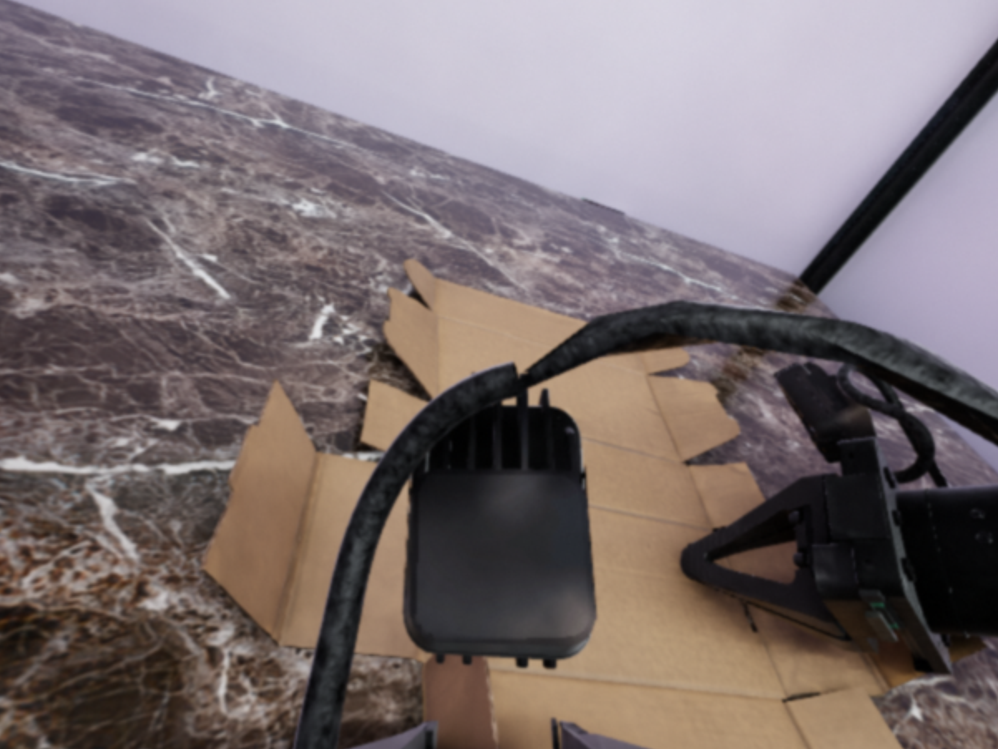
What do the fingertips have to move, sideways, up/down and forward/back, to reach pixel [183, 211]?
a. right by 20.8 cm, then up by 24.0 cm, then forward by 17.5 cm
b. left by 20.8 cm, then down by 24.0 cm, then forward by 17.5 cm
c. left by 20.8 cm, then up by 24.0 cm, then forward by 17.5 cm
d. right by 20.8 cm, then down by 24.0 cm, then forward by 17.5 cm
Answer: c.
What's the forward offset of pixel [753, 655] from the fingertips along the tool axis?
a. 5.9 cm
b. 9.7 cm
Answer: b.
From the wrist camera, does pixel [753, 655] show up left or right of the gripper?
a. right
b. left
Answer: a.
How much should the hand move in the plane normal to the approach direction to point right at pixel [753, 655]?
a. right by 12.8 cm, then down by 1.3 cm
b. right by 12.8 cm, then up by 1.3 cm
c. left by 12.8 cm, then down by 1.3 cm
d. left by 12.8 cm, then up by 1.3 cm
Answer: a.
